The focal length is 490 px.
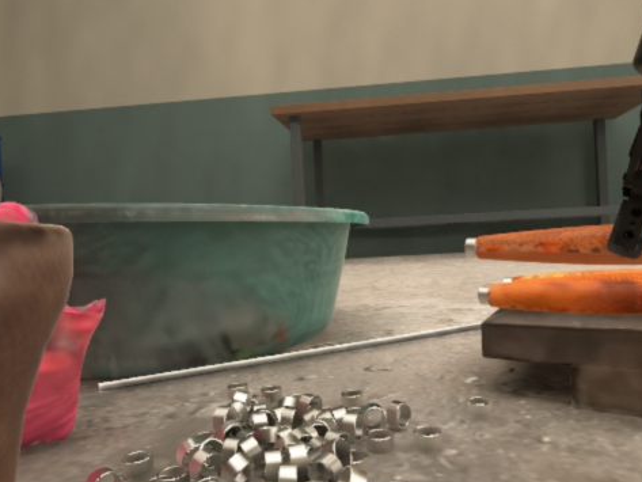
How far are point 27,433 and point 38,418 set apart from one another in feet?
0.042

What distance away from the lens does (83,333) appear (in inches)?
14.00

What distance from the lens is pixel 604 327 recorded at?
0.336 meters

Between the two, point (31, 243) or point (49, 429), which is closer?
point (31, 243)

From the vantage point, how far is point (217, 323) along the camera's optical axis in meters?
0.529

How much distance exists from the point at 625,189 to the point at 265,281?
14.27 inches

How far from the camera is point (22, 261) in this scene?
0.184 m

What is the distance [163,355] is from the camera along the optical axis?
1.691ft

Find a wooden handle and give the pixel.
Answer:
(540, 245)

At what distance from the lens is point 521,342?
1.210 feet

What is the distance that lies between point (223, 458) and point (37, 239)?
0.171 meters

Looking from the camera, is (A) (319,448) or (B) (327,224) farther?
(B) (327,224)

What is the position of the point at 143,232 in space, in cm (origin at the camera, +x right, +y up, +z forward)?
(-16.9, 0.8, 48.6)

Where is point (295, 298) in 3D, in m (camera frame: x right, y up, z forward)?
(-0.029, -0.068, 0.589)

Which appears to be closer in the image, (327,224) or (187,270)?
(187,270)

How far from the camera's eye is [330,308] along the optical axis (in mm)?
687

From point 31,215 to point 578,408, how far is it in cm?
43.5

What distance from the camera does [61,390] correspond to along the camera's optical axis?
0.353 metres
